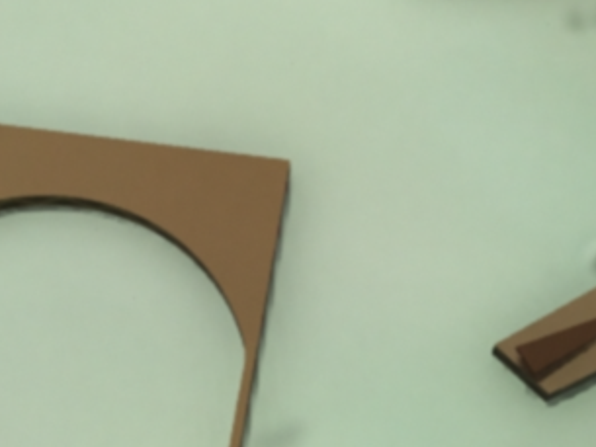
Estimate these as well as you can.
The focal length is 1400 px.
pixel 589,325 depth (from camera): 16.7 cm
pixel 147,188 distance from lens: 17.8 cm
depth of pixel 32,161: 18.0 cm
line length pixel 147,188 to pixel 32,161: 1.6 cm
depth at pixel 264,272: 17.2 cm
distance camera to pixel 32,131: 18.2 cm
